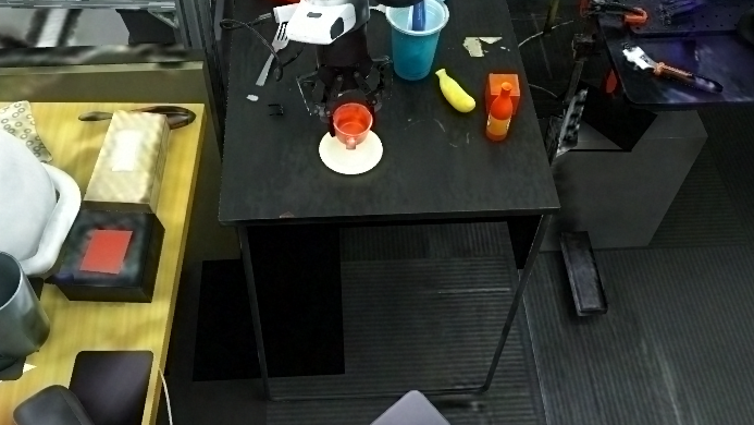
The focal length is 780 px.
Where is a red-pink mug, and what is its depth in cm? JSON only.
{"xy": [349, 134], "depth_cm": 113.2}
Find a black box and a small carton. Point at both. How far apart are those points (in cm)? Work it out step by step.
Black box: pixel (128, 243), depth: about 100.1 cm
Small carton: pixel (112, 179), depth: about 106.7 cm
Gap across the image: about 9.1 cm
Depth gap = 106.7 - 100.1 = 6.6 cm
Distance = sqrt(gap across the image^2 + depth gap^2) = sqrt(9.1^2 + 6.6^2) = 11.2 cm
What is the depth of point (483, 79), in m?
1.305
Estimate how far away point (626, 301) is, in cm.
188.9
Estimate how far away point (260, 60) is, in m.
1.318
